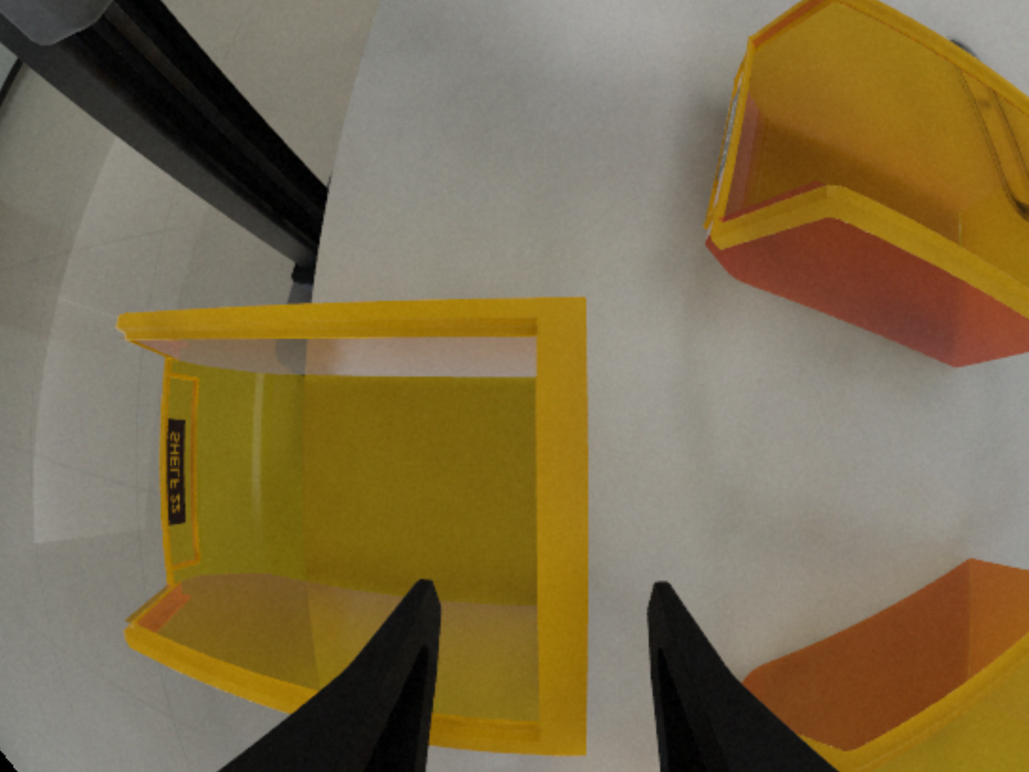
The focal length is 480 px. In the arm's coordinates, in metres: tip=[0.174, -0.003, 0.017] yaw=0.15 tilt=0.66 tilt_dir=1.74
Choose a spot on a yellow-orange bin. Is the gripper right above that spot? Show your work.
Yellow-orange bin: at (362, 438)
Spot straight below the gripper: (547, 568)
Gap right in the picture ~ -0.113 m
Gap up in the picture ~ 0.032 m
Picture right, in the arm's axes = (cos(yaw), sin(yaw)) = (cos(0.15), sin(0.15)) = (0.989, 0.149)
Picture up, in the arm's axes = (-sin(yaw), cos(yaw)) = (-0.149, 0.989)
Move = gap right * picture right + gap up * picture up = -0.113 * (0.989, 0.149) + 0.032 * (-0.149, 0.989) = (-0.117, 0.015) m
New position = tip + move = (0.174, -0.003) + (-0.117, 0.015) = (0.057, 0.012) m
Length of the move = sqrt((-0.117)**2 + 0.015**2) = 0.118 m
Lined up (within 0.02 m)? 0.118 >= 0.02, so no
